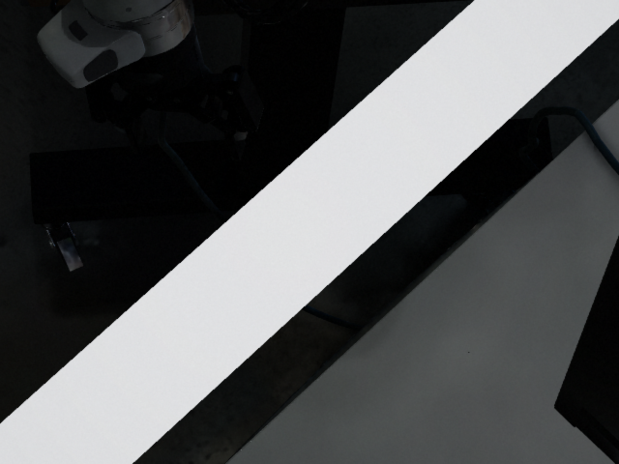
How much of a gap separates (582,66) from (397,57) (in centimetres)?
24.4

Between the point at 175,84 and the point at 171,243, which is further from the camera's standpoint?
the point at 171,243

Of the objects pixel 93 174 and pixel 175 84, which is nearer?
pixel 175 84

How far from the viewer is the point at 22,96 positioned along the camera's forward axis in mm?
3631

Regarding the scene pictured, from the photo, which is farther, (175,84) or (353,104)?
(353,104)

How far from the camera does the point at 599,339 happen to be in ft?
5.867

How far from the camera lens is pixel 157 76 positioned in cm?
233.6

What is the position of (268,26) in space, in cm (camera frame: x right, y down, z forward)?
(-4.5, -22.4, 303.3)

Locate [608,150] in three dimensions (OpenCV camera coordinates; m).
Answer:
(0.287, -0.078, 2.671)

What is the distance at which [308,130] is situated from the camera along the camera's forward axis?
3.305 metres

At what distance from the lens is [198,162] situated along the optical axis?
11.480ft

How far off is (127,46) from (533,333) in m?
0.546

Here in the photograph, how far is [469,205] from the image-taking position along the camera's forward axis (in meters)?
3.597

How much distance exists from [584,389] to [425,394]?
72.2cm

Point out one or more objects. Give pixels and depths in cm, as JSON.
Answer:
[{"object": "power cord", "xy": [194, 185], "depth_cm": 324.1}]

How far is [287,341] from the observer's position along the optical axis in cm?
351.8

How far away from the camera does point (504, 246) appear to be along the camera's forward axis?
8.685 feet

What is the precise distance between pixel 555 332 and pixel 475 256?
105 mm
